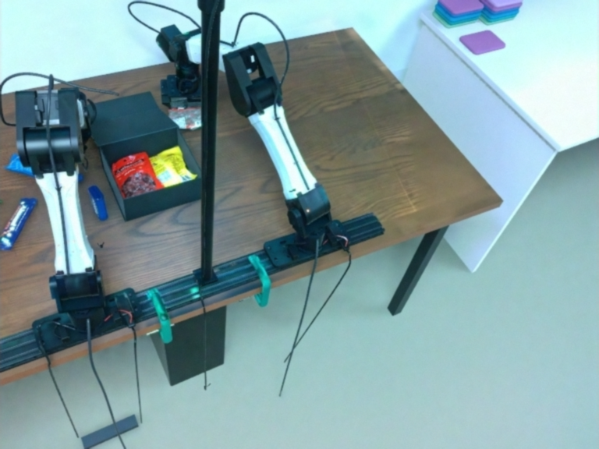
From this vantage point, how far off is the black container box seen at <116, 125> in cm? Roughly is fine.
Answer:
145
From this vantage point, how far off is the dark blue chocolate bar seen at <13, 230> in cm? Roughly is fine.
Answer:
124
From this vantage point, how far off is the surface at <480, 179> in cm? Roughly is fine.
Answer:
154
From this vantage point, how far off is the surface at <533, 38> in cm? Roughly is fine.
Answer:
201
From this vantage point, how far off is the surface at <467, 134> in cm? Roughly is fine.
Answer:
204
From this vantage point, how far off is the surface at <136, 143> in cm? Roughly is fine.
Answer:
138
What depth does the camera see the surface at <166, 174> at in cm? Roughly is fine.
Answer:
135
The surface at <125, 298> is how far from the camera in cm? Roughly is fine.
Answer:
113
